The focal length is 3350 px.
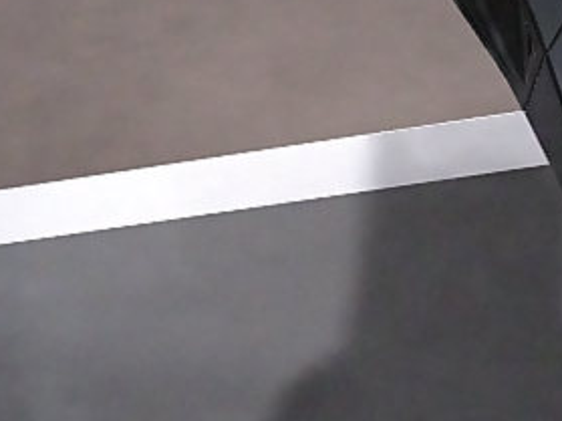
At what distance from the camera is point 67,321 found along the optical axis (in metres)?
0.894

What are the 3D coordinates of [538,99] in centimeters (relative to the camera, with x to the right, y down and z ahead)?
(4.2, -1.8, 54.2)

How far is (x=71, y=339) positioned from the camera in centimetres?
88.5

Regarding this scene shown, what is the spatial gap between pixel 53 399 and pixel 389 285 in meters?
0.098

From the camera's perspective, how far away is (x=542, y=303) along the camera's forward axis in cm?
87.0

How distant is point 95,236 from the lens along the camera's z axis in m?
0.939

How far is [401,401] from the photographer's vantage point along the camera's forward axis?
83.2cm

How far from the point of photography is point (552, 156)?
544mm

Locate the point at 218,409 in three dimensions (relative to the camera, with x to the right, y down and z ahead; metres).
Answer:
(-0.016, 0.050, 0.840)

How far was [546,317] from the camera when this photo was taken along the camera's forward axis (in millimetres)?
863

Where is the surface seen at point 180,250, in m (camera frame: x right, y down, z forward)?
(-0.028, 0.011, 0.924)

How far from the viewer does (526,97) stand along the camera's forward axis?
54.9cm

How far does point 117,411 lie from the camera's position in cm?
84.6
